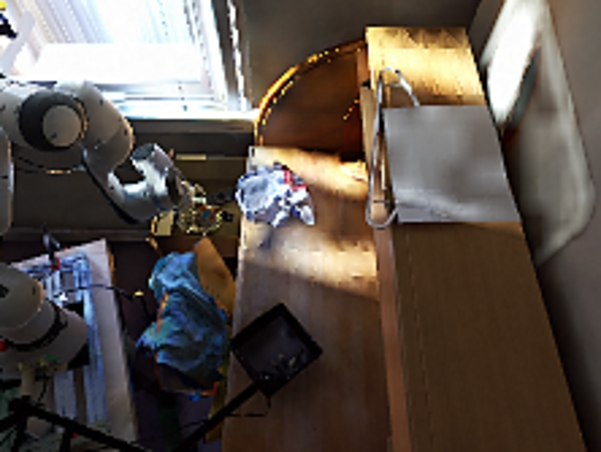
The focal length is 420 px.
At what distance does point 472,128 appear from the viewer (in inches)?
33.83

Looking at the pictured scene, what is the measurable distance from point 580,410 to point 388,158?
52.1 centimetres

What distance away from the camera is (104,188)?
0.981m

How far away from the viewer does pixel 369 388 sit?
99.3 centimetres

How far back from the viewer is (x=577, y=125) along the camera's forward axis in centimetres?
70.0

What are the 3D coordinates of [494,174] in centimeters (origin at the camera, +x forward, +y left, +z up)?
(80.2, -35.4, 8.8)

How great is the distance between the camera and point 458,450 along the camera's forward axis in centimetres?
55.2

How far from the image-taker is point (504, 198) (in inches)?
30.57

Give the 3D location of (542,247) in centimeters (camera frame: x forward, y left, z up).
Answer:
(77.8, -43.4, -4.6)

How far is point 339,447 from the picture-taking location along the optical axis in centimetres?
92.1

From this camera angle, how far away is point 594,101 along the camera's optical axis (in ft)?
2.185
